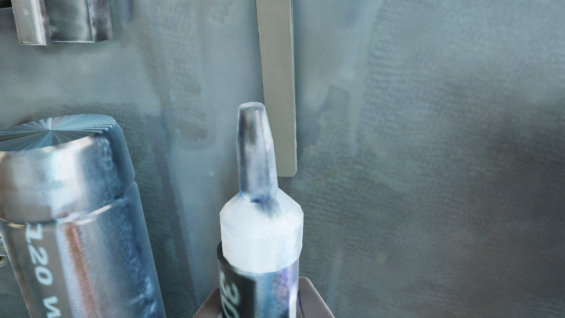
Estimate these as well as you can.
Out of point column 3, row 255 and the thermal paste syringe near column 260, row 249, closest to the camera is the thermal paste syringe near column 260, row 249.
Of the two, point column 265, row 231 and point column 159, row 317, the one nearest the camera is point column 265, row 231.
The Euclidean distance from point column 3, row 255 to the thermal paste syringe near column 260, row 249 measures 5.6 inches.
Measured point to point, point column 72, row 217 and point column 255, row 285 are 2.6 inches apart.
